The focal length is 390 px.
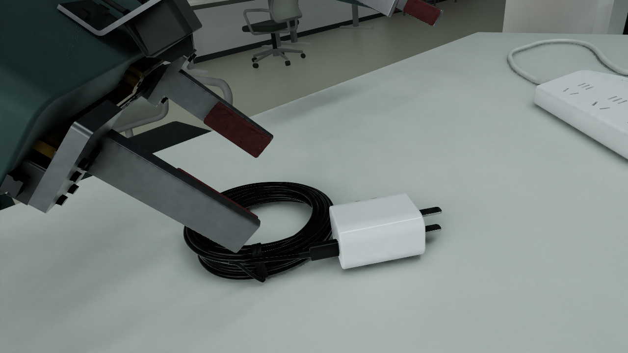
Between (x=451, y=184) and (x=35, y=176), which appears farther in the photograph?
(x=451, y=184)

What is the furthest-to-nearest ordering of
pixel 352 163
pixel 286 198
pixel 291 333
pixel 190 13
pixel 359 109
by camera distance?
pixel 359 109
pixel 352 163
pixel 286 198
pixel 291 333
pixel 190 13

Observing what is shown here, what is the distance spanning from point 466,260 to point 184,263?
17.4 cm

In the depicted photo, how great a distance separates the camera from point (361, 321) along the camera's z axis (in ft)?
0.65

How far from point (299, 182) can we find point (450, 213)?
125 mm

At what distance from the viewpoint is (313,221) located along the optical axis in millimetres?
245

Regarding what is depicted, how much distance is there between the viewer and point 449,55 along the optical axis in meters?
0.69

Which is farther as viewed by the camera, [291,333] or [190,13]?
[291,333]

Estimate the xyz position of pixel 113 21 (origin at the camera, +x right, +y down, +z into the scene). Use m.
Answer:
(-0.091, -0.070, 0.179)

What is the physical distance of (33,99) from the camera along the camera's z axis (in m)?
0.12

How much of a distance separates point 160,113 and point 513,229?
1.54 meters

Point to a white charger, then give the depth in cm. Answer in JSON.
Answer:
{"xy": [403, 223], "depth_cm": 21.9}

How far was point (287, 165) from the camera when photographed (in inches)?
14.37

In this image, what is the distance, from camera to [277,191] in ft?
0.98

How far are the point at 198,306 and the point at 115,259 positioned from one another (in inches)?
3.37

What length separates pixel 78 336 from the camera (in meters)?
0.21

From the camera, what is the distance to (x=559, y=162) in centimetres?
31.7

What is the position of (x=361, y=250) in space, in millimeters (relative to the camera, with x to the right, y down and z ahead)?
(26, 42, 221)
